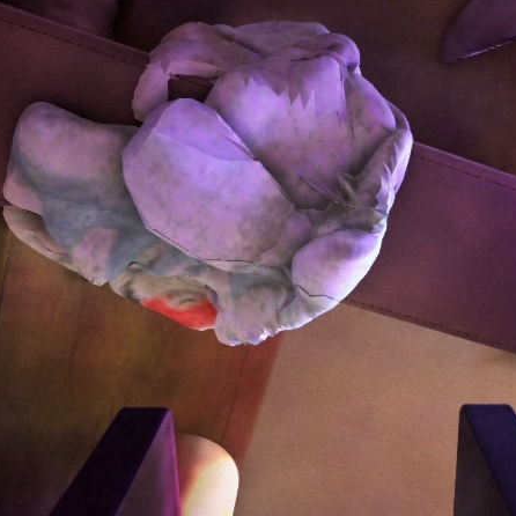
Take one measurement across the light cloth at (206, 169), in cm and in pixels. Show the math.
True size ≈ 21.6 cm
Edge pixels: (144, 306), (274, 21)
Size in the image = √((274 − 144)² + (306 − 21)²) = 313 px
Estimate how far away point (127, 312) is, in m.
1.019
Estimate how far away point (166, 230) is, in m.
0.247
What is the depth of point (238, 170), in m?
0.244
